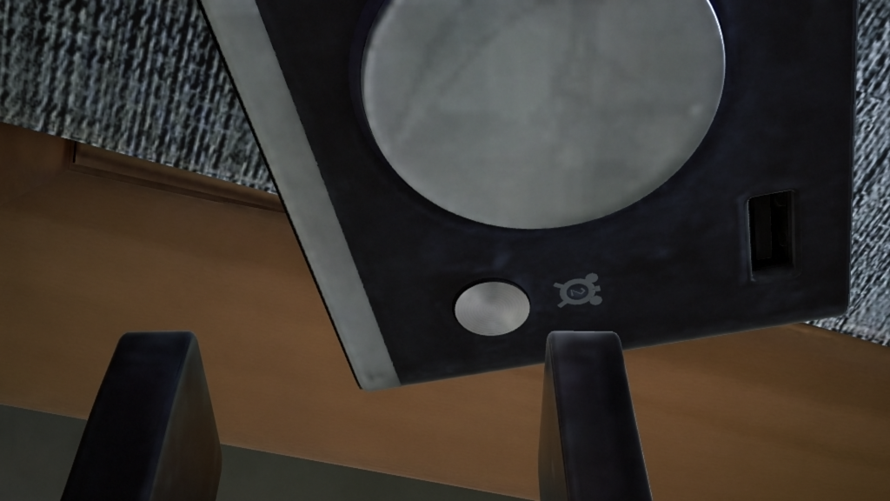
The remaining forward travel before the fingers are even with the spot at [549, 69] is 0.022 m.
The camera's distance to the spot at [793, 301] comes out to 0.134 m.
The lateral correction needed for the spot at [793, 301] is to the right.
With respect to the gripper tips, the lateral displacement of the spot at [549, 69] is 0.018 m right.
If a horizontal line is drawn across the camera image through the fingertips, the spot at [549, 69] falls above it.
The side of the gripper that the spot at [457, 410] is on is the right.
